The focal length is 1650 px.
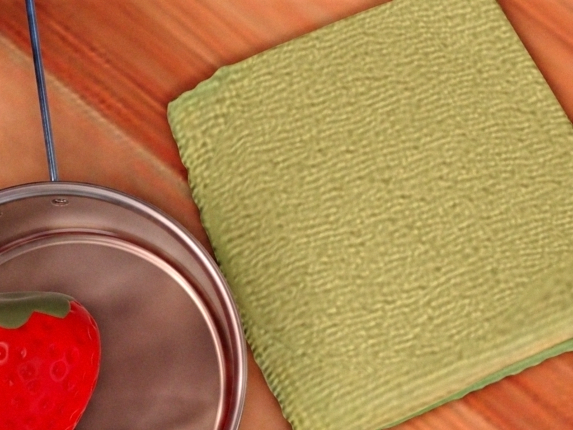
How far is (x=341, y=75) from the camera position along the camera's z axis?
44.0 centimetres

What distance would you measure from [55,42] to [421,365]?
0.442ft

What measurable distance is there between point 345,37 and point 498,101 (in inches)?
1.75

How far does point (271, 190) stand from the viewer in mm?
433

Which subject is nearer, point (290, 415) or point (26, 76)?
point (290, 415)

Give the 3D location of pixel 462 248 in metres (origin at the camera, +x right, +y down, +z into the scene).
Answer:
(0.045, 0.009, 0.425)

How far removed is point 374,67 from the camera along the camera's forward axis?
0.440m

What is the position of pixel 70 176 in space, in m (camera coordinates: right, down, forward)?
(-0.058, -0.010, 0.445)

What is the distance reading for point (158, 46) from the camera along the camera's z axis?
0.452 metres

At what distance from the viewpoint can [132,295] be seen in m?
0.435

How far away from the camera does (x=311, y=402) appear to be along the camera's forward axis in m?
0.418

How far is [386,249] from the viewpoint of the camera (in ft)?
1.399

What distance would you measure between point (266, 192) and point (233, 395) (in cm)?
6.0

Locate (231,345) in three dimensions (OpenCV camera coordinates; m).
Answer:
(-0.013, 0.032, 0.403)

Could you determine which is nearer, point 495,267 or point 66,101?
point 495,267

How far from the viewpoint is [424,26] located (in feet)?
1.449

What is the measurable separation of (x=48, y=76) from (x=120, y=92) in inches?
0.81

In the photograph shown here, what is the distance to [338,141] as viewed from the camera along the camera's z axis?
1.428ft

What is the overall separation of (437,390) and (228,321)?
2.23 inches

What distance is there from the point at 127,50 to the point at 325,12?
5.5cm
